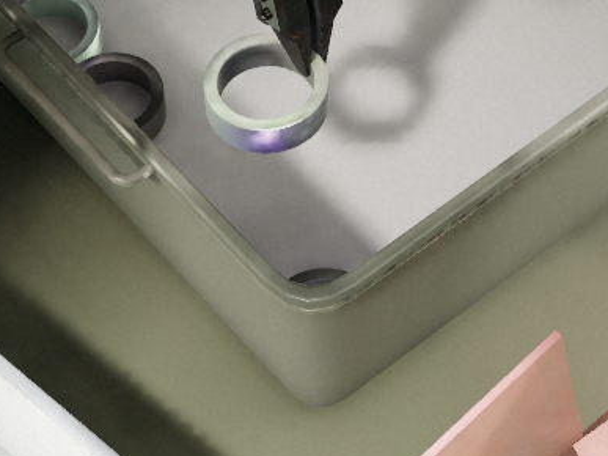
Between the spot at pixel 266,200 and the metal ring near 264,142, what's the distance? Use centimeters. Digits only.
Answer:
11.8
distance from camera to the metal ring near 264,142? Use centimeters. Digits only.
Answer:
78.5
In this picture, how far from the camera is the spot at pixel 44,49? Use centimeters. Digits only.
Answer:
82.0
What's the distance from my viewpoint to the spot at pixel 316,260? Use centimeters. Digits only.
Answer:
88.1
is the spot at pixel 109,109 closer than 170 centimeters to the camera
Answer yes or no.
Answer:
Yes.
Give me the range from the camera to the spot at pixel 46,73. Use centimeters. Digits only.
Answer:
86.4
